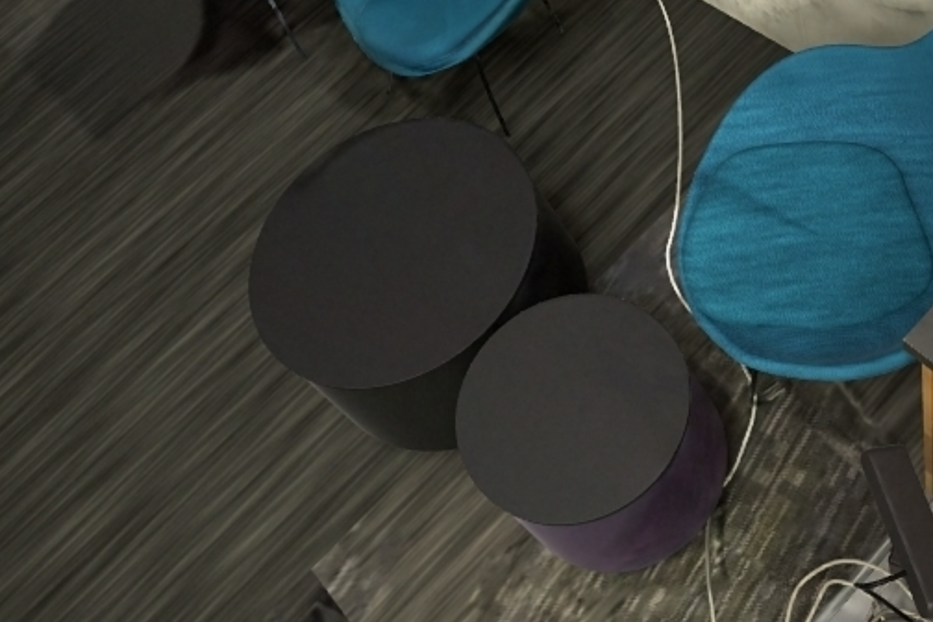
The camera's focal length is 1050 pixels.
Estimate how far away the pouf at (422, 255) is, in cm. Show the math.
True size ≈ 72.1 cm
Edges: (314, 386), (512, 149)
Size in the image = sqrt((512 - 314)^2 + (386 - 149)^2) = 309 px
Distance = focal length * true size / size in the image = 1050 * 72.1 / 309 = 245.0 cm
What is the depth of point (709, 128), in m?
2.93
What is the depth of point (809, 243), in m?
2.24
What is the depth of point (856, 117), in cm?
230.5
